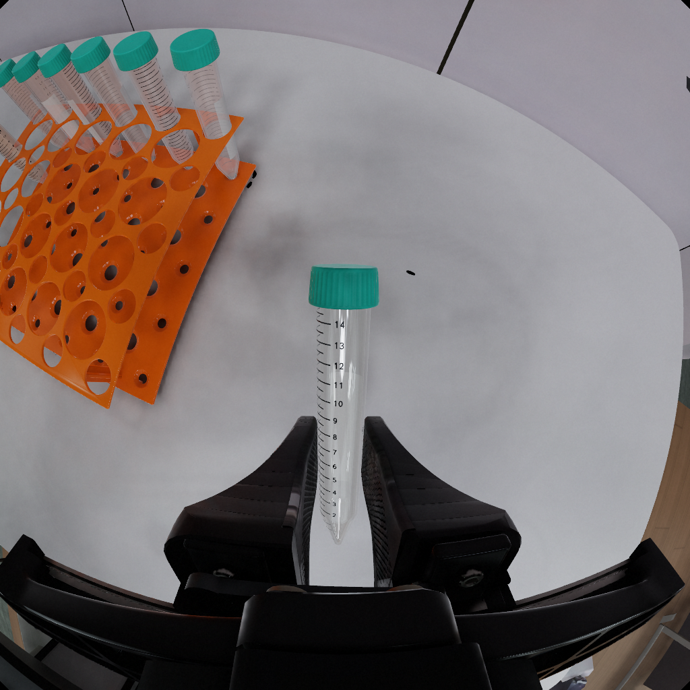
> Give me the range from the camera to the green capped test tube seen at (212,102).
about 121 mm
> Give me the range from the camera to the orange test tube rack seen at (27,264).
about 127 mm
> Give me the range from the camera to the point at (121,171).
about 139 mm
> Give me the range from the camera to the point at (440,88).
about 235 mm
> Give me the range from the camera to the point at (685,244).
about 267 mm
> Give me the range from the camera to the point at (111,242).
about 180 mm
